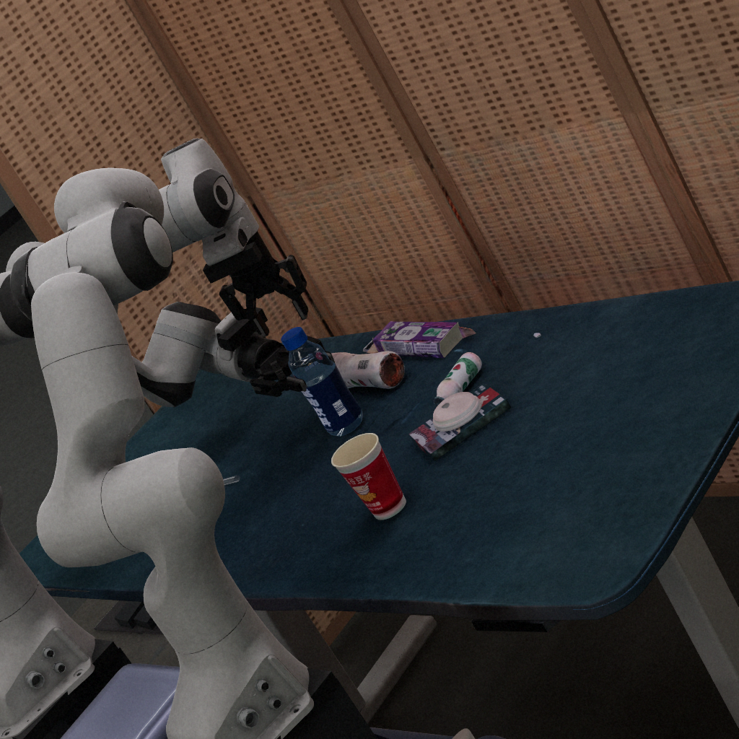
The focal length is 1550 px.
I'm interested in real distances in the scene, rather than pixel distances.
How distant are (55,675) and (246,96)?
54.32 inches

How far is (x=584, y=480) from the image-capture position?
212.3 cm

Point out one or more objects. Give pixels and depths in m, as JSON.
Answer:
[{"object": "red paper cup", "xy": [364, 460], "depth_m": 2.250}, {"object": "blue bottle", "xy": [342, 403], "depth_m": 2.585}, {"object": "flat box", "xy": [431, 436], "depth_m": 2.418}, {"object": "purple box", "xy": [421, 340], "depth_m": 2.705}]

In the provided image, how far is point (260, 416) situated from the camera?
2858mm

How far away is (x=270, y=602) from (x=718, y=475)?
123.3 centimetres

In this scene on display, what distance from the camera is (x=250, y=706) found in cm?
193.6

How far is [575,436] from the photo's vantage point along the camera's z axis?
2.233m

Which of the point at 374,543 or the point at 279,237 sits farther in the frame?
the point at 279,237

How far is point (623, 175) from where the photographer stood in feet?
9.210

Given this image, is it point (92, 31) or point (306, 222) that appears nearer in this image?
point (92, 31)

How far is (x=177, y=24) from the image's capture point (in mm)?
3190

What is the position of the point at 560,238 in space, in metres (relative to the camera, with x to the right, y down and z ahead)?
(0.369, -0.253, 2.993)

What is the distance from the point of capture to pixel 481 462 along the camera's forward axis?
2.307 m

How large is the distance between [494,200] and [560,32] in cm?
43.5

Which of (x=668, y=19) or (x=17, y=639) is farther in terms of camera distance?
(x=668, y=19)

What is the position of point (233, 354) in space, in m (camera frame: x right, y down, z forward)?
(-0.235, -0.026, 2.669)

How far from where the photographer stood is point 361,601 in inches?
84.97

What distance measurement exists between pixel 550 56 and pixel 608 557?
1113 mm
